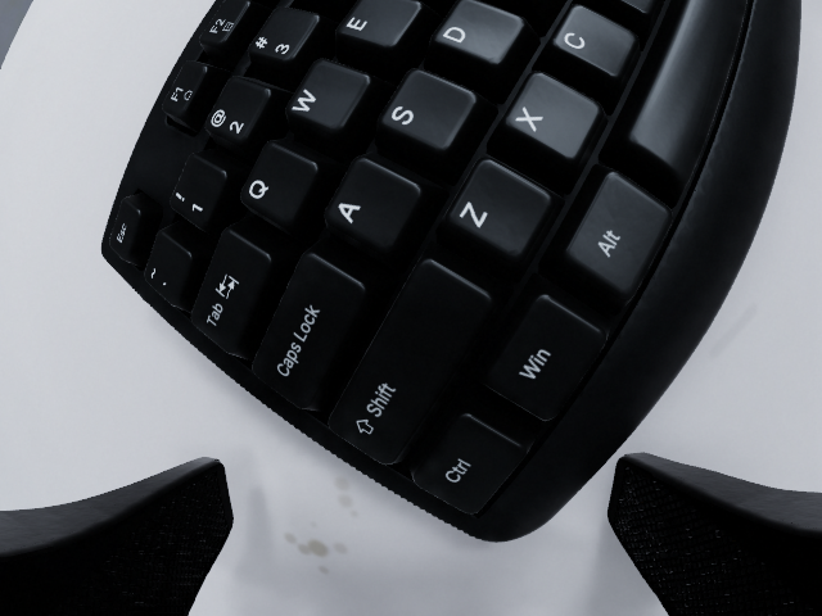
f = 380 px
- the move, not forward, that aims the claw at the spot at (247,214)? (in centimeters) A rough figure will do.
- 4 cm to the left; 7 cm up.
- lateral delta fingertips to the spot at (122,273)
(in centimeters) A rough figure will do.
- 8 cm to the left.
- Please report the left/right offset of the spot at (199,344) from the gripper. (in centimeters) A rough figure will do.
- 5 cm to the left.
